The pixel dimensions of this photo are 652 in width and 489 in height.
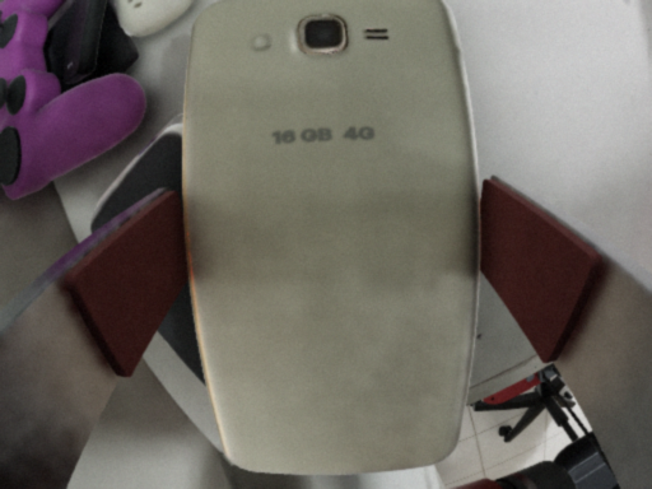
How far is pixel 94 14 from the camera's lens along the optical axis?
0.093 metres

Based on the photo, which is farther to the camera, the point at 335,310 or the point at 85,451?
the point at 85,451

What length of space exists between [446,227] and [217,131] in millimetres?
62

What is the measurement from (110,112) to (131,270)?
9.7 centimetres

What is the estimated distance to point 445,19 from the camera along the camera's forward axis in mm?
66

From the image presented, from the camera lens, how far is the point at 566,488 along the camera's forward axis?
105mm

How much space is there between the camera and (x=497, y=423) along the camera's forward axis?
1.128m

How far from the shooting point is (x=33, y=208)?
127 mm

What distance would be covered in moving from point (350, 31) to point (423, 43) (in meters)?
0.020

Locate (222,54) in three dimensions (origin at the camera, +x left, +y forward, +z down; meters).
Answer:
(0.028, 0.069, -0.051)

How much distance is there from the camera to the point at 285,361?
3.01 inches

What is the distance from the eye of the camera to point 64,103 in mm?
94

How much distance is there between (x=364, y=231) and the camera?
0.239 ft

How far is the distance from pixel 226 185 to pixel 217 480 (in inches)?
8.60

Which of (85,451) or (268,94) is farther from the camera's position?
(85,451)

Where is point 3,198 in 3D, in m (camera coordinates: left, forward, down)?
(0.183, 0.105, -0.026)

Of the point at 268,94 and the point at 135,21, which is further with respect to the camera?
the point at 135,21
